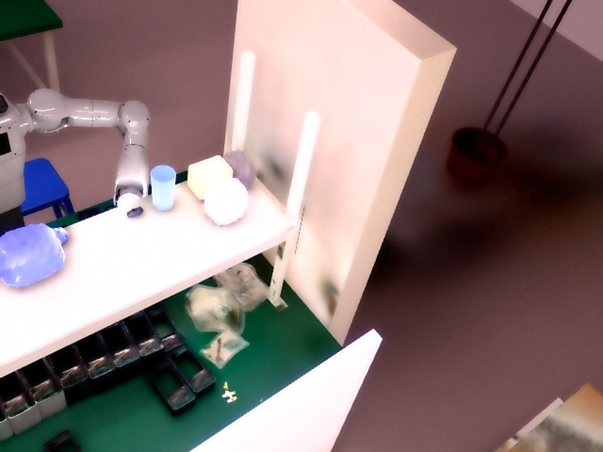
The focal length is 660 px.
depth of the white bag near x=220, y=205 1.88 meters
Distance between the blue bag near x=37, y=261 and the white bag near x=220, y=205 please 0.51 meters
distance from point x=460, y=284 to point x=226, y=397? 1.82 meters
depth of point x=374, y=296 3.36 meters
